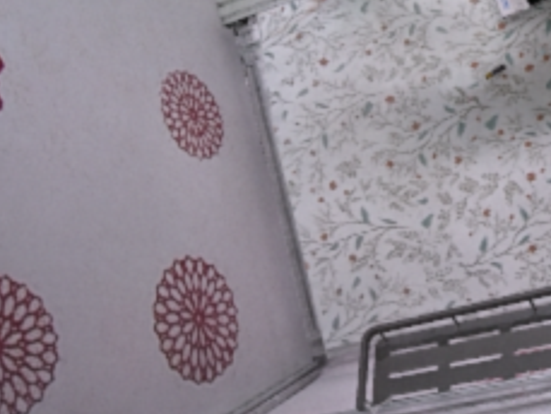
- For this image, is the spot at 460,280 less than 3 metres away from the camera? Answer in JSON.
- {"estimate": true}
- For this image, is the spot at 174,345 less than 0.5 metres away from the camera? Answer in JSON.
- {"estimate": false}
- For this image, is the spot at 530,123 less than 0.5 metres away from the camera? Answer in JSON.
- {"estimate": false}
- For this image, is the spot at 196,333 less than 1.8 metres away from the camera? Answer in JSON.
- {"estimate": true}
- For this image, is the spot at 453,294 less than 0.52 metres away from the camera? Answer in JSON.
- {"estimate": false}
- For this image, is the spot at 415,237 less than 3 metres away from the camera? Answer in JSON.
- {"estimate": true}
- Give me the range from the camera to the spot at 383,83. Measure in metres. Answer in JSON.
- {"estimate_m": 1.29}
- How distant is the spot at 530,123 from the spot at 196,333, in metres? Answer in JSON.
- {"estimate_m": 0.68}
